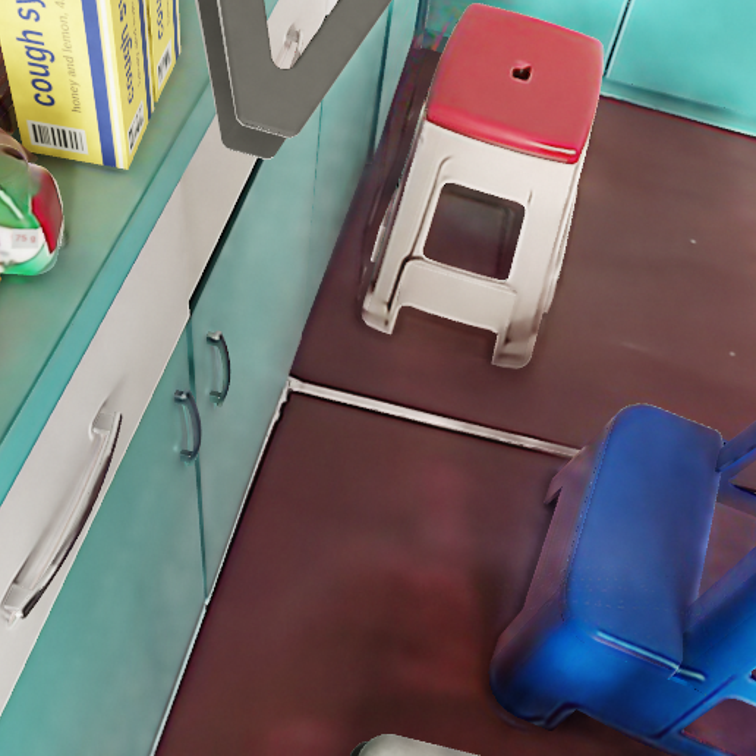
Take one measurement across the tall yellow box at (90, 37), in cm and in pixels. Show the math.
Physical size ≈ 9.1 cm
Endpoints: (1, 44), (147, 33)
Size in the image = √((147 − 1)² + (44 − 33)²) = 146 px
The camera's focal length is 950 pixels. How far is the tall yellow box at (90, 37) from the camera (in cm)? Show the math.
Depth = focal length × physical size ÷ size in the image = 950 × 9.1 ÷ 146 = 59.2 cm
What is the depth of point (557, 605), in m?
1.22
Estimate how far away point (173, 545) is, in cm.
102.7
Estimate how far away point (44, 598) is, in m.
0.64
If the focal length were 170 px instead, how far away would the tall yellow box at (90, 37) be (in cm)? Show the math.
Depth = focal length × physical size ÷ size in the image = 170 × 9.1 ÷ 146 = 10.6 cm
